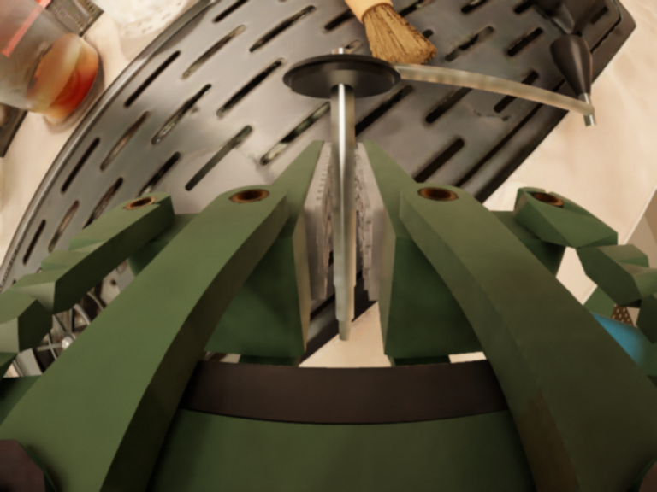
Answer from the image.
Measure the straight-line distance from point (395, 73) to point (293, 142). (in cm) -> 5.9
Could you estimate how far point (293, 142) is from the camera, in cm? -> 13.8
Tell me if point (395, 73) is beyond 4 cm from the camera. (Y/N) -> Y.
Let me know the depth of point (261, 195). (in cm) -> 4.6
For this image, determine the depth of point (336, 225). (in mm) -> 114
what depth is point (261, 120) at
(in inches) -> 5.4
